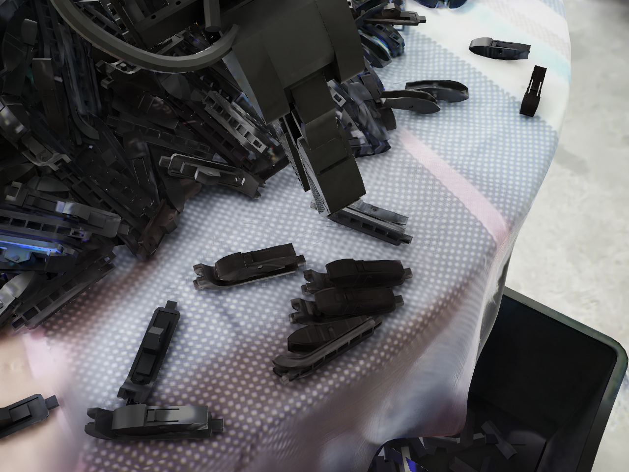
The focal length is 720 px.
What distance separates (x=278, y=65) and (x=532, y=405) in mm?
1055

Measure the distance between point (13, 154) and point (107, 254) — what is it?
8.9cm

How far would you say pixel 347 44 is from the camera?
1.052 feet

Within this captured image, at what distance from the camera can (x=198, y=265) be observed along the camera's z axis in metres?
0.475

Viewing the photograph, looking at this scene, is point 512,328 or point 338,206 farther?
point 512,328

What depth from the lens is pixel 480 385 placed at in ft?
4.157

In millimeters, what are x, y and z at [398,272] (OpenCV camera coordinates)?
(56, 25, 485)

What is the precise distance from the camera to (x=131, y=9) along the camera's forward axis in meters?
0.317

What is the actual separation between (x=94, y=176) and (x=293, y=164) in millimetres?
137

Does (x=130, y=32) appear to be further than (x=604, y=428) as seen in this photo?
No

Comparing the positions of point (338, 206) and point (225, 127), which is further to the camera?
point (225, 127)

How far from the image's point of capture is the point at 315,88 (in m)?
0.345

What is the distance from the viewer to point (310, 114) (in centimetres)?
35.4

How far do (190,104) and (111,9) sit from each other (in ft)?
0.630

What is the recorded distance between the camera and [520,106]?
24.37 inches

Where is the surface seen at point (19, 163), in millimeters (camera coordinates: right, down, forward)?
(-201, -49, 492)

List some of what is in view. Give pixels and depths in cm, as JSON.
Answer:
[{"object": "black plastic component", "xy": [282, 254], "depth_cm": 48.2}]

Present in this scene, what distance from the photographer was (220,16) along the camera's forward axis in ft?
1.022
